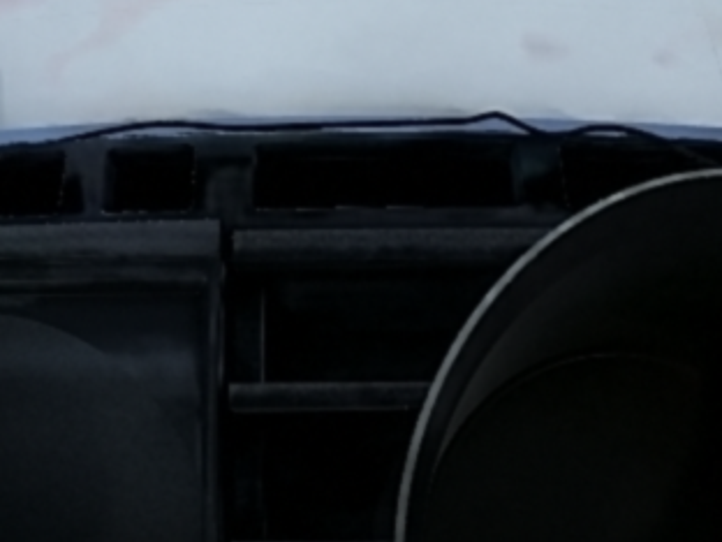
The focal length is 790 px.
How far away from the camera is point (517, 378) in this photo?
0.977 ft

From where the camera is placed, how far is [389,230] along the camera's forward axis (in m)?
0.32

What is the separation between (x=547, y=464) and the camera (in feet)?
0.94

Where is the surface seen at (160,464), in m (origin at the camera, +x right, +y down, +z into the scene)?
(-0.077, 0.074, 0.292)

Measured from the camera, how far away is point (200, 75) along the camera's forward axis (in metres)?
0.39

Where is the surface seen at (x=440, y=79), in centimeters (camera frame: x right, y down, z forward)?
(4.0, -9.6, 38.9)

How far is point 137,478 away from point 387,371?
12.2 cm

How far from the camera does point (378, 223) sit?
0.33m

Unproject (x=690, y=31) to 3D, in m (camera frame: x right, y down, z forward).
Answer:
(0.186, -0.137, 0.409)

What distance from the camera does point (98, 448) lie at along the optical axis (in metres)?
0.29

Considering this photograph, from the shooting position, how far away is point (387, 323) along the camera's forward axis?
1.158ft

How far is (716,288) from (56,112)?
1.031ft

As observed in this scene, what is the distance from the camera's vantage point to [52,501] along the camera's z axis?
28.5 cm

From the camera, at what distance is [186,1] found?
0.40 m
